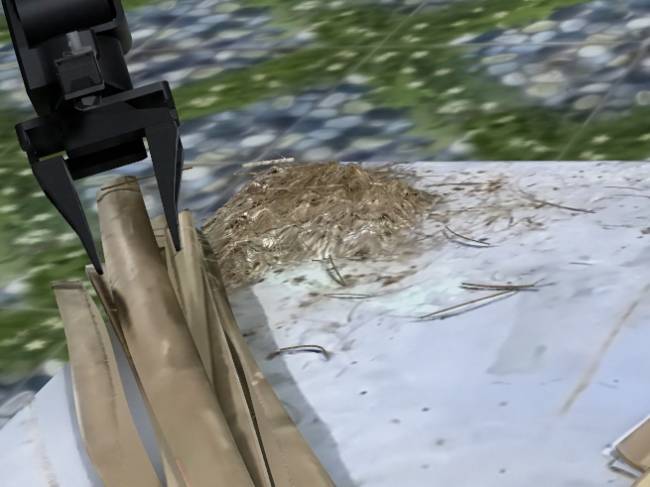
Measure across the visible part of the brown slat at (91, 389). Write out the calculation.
Real size ≈ 3.0 cm
Opposite edges: (74, 395), (121, 379)
Size in pixels = √((121 - 74)² + (395 - 379)²) = 50 px
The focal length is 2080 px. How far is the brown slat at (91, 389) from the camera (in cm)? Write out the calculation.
Distance from the camera = focal length · real size / size in pixels = 2080 · 3.0 / 50 = 124.8 cm
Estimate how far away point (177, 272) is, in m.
1.36
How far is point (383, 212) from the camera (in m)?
1.44
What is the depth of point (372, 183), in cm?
146.9
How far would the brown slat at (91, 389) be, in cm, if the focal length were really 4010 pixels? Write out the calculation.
Distance from the camera = focal length · real size / size in pixels = 4010 · 3.0 / 50 = 240.6 cm
